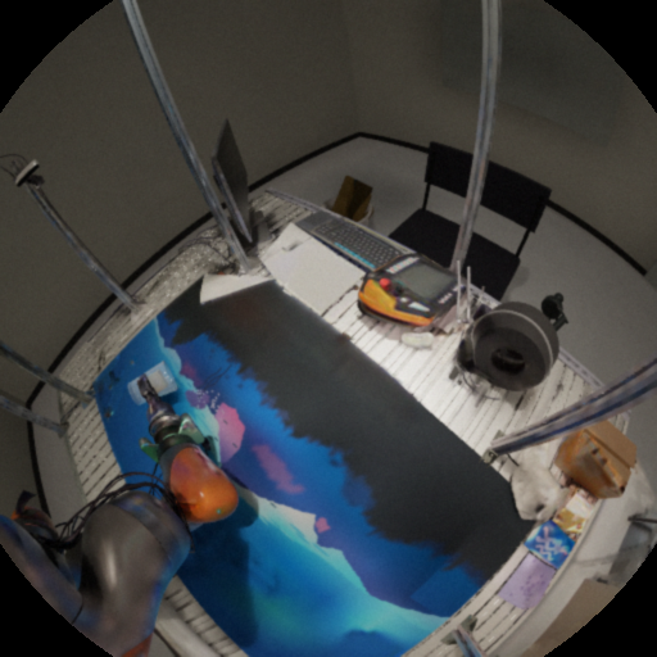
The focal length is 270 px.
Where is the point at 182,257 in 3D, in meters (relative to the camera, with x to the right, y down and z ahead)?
(-0.653, -0.319, 1.063)

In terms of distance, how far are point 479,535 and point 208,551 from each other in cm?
64.5

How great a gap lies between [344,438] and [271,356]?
0.981 feet

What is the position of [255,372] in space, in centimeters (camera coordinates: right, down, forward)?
(-19.7, 12.0, 71.2)

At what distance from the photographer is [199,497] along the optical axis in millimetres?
356

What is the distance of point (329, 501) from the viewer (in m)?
0.518

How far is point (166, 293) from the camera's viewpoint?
3.152ft

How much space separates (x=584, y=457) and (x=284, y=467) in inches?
28.43

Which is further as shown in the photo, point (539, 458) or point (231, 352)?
point (231, 352)

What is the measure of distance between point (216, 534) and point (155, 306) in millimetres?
849

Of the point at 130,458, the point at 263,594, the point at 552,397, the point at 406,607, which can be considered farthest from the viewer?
the point at 130,458

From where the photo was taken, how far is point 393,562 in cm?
41.9

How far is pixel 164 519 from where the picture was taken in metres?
0.246

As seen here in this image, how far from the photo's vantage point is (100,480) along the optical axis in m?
0.587

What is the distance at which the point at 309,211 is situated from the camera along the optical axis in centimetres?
107.3

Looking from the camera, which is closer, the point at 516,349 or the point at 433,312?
the point at 516,349

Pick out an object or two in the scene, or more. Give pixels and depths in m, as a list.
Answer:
- lavender packet (531, 557): 0.334 m
- brown cardboard box (597, 448): 0.365 m
- clear cup (161, 383): 0.610 m
- white paper sheets (322, 276): 0.857 m
- black computer monitor (240, 216): 0.726 m

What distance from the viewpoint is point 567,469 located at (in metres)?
0.413
